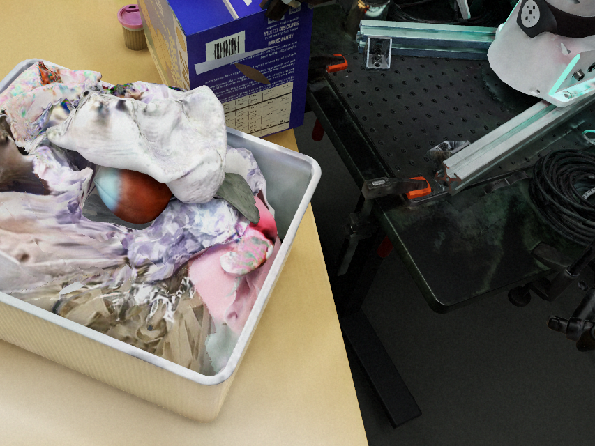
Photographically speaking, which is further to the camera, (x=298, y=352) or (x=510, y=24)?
(x=510, y=24)

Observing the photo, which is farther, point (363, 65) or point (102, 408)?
point (363, 65)

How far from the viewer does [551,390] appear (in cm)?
162.4

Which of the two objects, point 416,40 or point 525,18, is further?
point 416,40

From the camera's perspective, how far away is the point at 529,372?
164.4 centimetres

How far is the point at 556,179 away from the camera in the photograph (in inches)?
37.74

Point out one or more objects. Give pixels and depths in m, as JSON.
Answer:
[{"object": "white crumpled cloth", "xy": [190, 122], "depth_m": 0.700}]

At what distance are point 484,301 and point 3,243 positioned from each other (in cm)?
135.0

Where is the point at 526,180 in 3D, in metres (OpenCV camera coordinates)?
(0.347, -0.065, 0.997)

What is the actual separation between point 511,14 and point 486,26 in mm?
130

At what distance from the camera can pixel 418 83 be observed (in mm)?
1067

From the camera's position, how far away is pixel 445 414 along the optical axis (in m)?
1.553

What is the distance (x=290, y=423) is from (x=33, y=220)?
0.358m

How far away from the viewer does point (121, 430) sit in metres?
0.707

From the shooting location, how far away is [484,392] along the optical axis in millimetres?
1598

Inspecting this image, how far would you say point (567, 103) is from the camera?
1.010 m

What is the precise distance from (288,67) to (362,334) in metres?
0.865

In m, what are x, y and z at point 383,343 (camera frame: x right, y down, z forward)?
(0.216, 0.303, 1.635)
